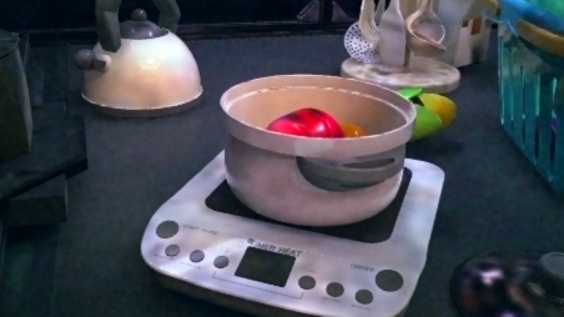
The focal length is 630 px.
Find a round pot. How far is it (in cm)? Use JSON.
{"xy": [367, 170], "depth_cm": 31.3}
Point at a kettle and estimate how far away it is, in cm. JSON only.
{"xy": [132, 30], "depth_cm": 61.2}
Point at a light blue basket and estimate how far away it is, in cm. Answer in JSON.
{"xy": [539, 25], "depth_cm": 43.7}
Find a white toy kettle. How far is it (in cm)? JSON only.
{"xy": [109, 86], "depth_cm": 60.2}
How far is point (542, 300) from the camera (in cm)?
33.6
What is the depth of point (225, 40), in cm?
90.5
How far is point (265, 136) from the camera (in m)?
0.331
